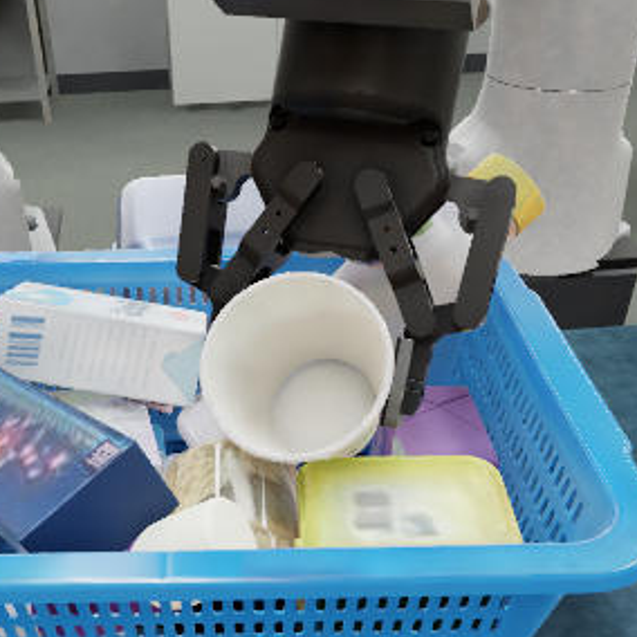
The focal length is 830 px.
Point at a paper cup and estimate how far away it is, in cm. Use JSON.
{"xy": [321, 377], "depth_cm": 41.0}
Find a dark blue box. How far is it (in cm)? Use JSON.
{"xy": [77, 474], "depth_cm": 30.2}
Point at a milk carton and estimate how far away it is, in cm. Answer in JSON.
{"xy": [111, 337], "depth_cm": 42.4}
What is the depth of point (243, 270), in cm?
35.5
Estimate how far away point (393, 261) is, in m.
0.331
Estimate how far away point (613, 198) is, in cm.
68.6
